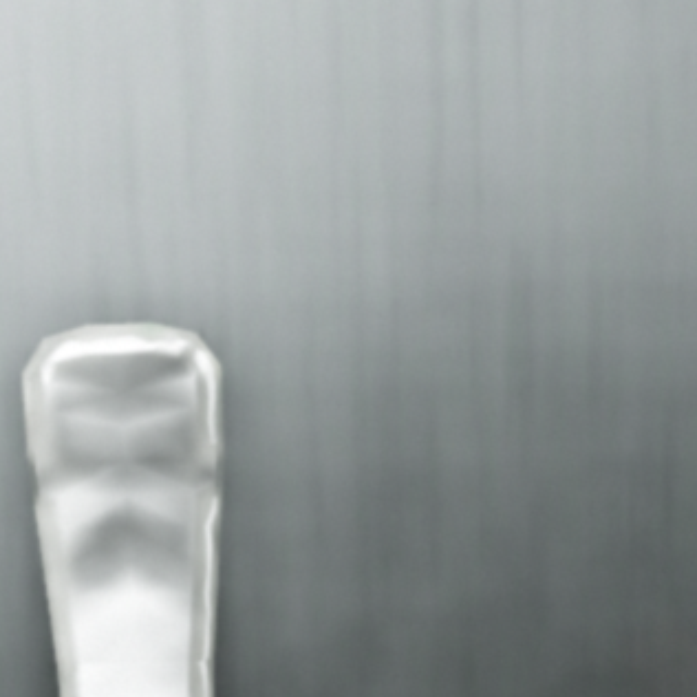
(1) Compute the depth of the spot at pixel [415, 212] in camera coordinates. Give it in inches.
Solution: 6.2 inches
(2) From the camera, how far is the spot at pixel [367, 693] in inches?
Solution: 6.5 inches
(3) How far do you reckon the spot at pixel [340, 186] is from the spot at pixel [241, 411] in inches?
Solution: 0.8 inches
(4) Camera distance of the spot at pixel [479, 548] in inches?
Solution: 6.5 inches
(5) Could you estimate how far the spot at pixel [340, 186] is from the camera in inches?
Solution: 6.2 inches
(6) Compute the depth of the spot at pixel [567, 188] in camera coordinates. Give it in inches.
Solution: 6.3 inches
